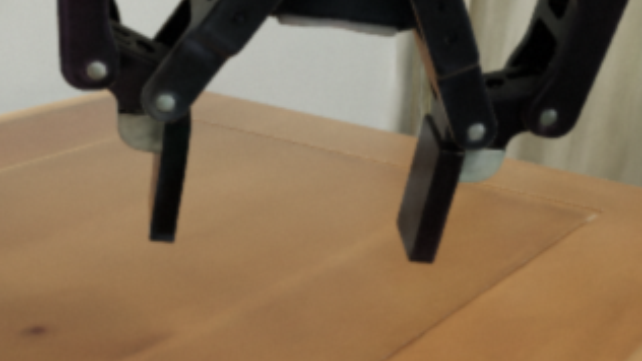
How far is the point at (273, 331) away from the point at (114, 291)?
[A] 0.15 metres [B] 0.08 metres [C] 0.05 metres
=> B
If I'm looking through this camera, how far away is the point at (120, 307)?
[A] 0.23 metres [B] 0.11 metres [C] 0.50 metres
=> C
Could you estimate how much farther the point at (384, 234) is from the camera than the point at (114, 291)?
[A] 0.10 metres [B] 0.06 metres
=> A
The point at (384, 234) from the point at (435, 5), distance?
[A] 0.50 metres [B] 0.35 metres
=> B
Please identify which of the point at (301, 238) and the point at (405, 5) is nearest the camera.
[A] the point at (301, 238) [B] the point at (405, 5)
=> B
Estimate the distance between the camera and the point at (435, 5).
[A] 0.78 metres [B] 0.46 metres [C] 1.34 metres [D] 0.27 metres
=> D
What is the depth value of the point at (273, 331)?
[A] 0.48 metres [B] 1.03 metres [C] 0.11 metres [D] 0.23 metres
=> A
